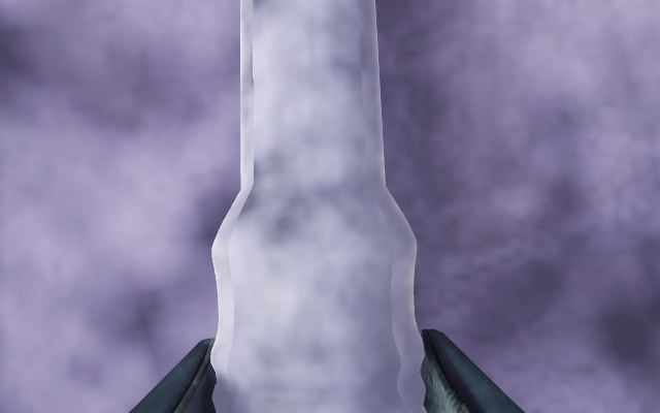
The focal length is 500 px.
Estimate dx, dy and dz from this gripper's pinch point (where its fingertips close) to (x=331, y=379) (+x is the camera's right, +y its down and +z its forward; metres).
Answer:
(0.003, -0.005, -0.025)

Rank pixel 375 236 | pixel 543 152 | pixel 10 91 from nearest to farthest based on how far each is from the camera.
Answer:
pixel 375 236 → pixel 10 91 → pixel 543 152

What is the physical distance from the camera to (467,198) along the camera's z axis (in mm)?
127

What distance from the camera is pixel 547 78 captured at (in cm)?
12.6

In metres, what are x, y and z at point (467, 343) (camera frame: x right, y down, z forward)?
(0.034, 0.034, 0.126)

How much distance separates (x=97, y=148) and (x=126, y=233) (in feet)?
0.067

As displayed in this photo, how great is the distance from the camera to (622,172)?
132 mm

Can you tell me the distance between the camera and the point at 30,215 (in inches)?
4.32

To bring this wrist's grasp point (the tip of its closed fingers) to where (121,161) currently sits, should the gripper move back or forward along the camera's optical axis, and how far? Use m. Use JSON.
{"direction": "forward", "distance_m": 0.018}

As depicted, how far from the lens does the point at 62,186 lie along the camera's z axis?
0.111 meters

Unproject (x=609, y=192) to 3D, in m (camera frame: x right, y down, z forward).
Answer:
(0.074, -0.004, 0.132)

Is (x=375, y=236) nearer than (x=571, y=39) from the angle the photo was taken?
Yes

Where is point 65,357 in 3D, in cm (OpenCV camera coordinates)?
(-5.8, 3.3, 11.1)

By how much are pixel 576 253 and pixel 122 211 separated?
0.114 metres

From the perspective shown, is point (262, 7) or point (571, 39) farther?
point (571, 39)

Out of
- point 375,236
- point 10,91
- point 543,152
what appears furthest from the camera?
point 543,152

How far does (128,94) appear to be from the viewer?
11.7 centimetres

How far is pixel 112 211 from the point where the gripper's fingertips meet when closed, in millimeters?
57

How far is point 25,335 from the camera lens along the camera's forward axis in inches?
4.30

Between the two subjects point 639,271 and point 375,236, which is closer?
point 375,236

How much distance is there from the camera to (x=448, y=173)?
12.5 cm

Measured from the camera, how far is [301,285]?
7.5cm

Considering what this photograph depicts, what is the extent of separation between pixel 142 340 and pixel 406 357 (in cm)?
6.7

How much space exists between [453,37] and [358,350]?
8.4cm

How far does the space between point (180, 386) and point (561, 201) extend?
103mm

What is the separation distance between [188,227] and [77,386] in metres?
0.042

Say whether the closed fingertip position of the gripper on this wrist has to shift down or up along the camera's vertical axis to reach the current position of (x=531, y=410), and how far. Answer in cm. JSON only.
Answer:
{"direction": "down", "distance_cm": 2.0}
